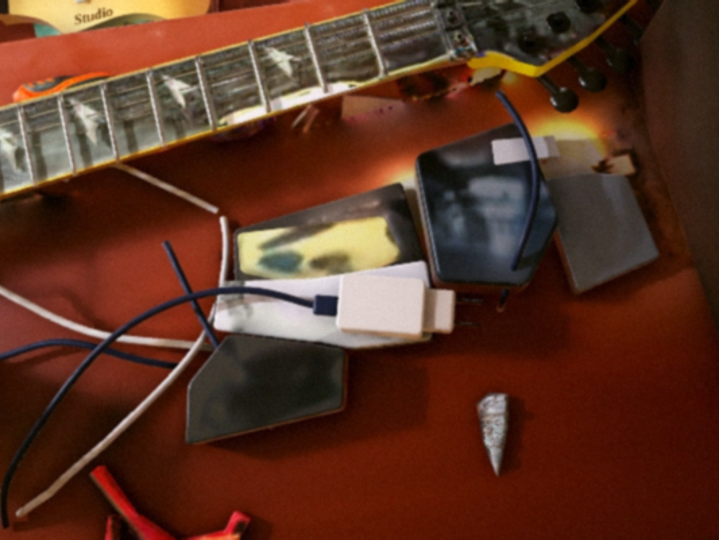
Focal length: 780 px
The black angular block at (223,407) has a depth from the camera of 418mm.
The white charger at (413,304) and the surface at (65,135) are 205mm apart.
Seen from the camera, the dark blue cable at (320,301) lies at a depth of 421mm.
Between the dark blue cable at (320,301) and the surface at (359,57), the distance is 133mm.
